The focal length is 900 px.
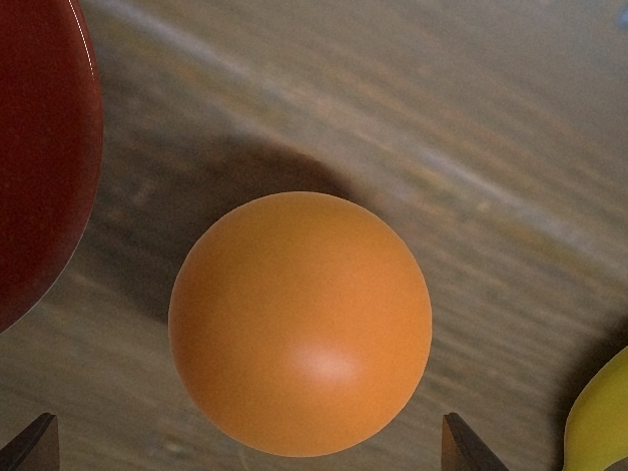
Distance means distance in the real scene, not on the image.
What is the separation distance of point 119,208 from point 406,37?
0.342ft

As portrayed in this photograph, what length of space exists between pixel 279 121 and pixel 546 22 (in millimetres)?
83

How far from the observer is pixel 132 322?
0.306m

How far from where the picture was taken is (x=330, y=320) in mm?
226

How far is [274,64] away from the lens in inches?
10.42

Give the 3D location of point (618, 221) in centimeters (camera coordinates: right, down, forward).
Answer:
(9.8, -0.4, 29.3)

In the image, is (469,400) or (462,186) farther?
(469,400)

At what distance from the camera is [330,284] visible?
228mm

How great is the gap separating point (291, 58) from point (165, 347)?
112 mm

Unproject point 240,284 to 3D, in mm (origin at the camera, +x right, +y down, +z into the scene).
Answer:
(-19, 12, 230)

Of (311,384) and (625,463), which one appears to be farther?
(625,463)

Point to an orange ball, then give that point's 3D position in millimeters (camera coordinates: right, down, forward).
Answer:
(323, 359), at (2, 31, 225)

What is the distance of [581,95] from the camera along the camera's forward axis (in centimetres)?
27.2

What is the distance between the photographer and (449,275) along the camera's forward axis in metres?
0.301

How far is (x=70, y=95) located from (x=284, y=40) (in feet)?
0.230

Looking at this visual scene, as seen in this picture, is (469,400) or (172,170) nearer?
(172,170)

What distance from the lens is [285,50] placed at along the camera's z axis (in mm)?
263

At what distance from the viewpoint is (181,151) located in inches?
10.91
